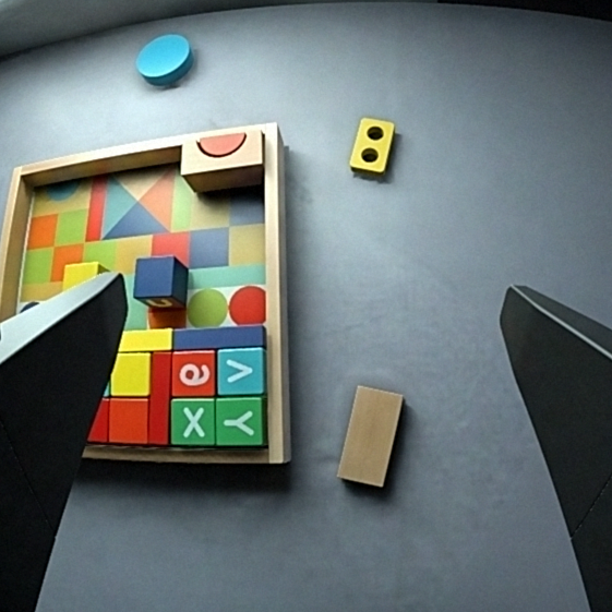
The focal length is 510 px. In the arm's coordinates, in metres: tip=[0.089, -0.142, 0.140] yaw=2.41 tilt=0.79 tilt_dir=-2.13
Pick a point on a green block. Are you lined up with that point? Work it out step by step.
Green block: at (195, 431)
Where the gripper would land, going straight down: (354, 385)
Error right in the image: about -0.095 m
Error up in the image: about -0.032 m
Image right, in the arm's axes = (cos(yaw), sin(yaw)) = (cos(2.41), sin(2.41)) = (-0.744, 0.668)
Image up, in the arm's axes = (-sin(yaw), cos(yaw)) = (-0.668, -0.744)
Move = error right * image right + error up * image up = -0.095 * (-0.744, 0.668) + (-0.032) * (-0.668, -0.744) = (0.092, -0.040) m
Target = tip + move = (0.089, -0.142) + (0.092, -0.040) = (0.181, -0.182) m
Distance to move = sqrt(0.092^2 + (-0.040)^2) = 0.100 m
Lined up (within 0.02 m)? 0.100 >= 0.02, so no
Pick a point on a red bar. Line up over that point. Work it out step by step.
Red bar: at (162, 396)
Where the gripper would land, going straight down: (354, 385)
Error right in the image: about -0.118 m
Error up in the image: about -0.012 m
Image right, in the arm's axes = (cos(yaw), sin(yaw)) = (cos(2.41), sin(2.41)) = (-0.744, 0.668)
Image up, in the arm's axes = (-sin(yaw), cos(yaw)) = (-0.668, -0.744)
Move = error right * image right + error up * image up = -0.118 * (-0.744, 0.668) + (-0.012) * (-0.668, -0.744) = (0.096, -0.070) m
Target = tip + move = (0.089, -0.142) + (0.096, -0.070) = (0.185, -0.212) m
Distance to move = sqrt(0.096^2 + (-0.070)^2) = 0.119 m
Lined up before moving (within 0.02 m)? 0.119 >= 0.02, so no
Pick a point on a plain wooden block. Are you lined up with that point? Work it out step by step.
Plain wooden block: at (370, 443)
Where the gripper would land, going straight down: (354, 385)
Error right in the image: about 0.011 m
Error up in the image: about -0.038 m
Image right, in the arm's axes = (cos(yaw), sin(yaw)) = (cos(2.41), sin(2.41)) = (-0.744, 0.668)
Image up, in the arm's axes = (-sin(yaw), cos(yaw)) = (-0.668, -0.744)
Move = error right * image right + error up * image up = 0.011 * (-0.744, 0.668) + (-0.038) * (-0.668, -0.744) = (0.017, 0.036) m
Target = tip + move = (0.089, -0.142) + (0.017, 0.036) = (0.106, -0.106) m
Distance to move = sqrt(0.017^2 + 0.036^2) = 0.040 m
Lined up (within 0.02 m)? 0.040 >= 0.02, so no
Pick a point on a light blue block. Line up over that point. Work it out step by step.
Light blue block: at (250, 363)
Where the gripper would land, going straight down: (354, 385)
Error right in the image: about -0.061 m
Error up in the image: about 0.010 m
Image right, in the arm's axes = (cos(yaw), sin(yaw)) = (cos(2.41), sin(2.41)) = (-0.744, 0.668)
Image up, in the arm's axes = (-sin(yaw), cos(yaw)) = (-0.668, -0.744)
Move = error right * image right + error up * image up = -0.061 * (-0.744, 0.668) + 0.010 * (-0.668, -0.744) = (0.039, -0.048) m
Target = tip + move = (0.089, -0.142) + (0.039, -0.048) = (0.128, -0.190) m
Distance to move = sqrt(0.039^2 + (-0.048)^2) = 0.062 m
Lined up before moving (within 0.02 m)? 0.062 >= 0.02, so no
